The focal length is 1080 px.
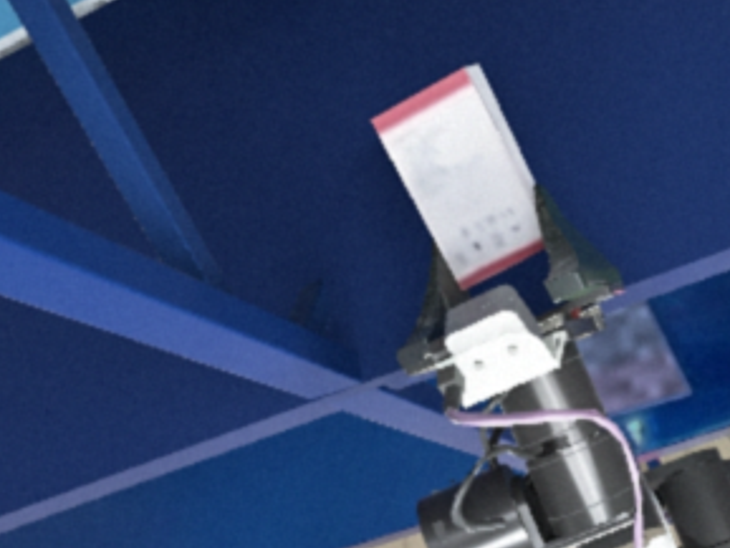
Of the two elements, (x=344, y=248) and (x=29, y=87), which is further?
(x=29, y=87)

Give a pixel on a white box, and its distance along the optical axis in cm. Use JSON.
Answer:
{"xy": [433, 130], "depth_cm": 67.9}

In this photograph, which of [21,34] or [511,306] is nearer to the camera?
[511,306]

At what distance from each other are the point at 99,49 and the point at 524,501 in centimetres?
60.3

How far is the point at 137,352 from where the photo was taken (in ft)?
2.921

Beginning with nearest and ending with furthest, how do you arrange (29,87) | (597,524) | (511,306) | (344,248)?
(511,306)
(597,524)
(344,248)
(29,87)

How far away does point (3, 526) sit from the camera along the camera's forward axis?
3.146ft

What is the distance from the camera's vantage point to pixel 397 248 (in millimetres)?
805

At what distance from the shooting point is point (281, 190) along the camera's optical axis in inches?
34.19

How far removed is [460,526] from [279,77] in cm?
44.5

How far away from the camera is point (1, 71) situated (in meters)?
1.054

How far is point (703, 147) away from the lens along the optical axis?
2.353 feet

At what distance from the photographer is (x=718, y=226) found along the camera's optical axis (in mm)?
697

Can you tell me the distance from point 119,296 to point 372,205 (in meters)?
0.293

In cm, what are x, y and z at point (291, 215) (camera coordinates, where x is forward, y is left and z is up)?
(85.7, 5.6, 4.5)

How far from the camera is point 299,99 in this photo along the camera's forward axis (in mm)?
885

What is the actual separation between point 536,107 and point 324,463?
0.823 m

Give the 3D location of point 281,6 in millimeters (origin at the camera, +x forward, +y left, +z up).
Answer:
(920, 68, 222)
